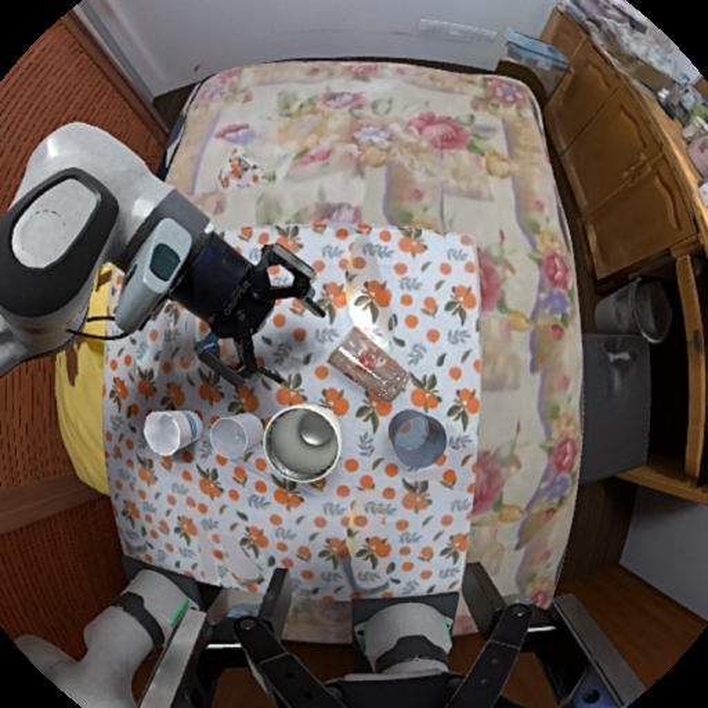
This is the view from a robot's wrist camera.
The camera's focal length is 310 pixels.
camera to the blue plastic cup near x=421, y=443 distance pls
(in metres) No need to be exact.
Close to 0.45 m.
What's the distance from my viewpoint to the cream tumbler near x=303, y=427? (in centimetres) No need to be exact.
The depth is 45 cm.
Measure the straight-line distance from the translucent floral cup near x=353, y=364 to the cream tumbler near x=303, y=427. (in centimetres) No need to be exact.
Somewhere around 13 cm.
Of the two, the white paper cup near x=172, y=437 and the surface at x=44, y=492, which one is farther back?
The more distant is the surface at x=44, y=492.
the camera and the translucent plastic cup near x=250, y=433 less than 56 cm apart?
Yep
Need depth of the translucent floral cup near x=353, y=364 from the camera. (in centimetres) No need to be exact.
Estimated at 41 cm.
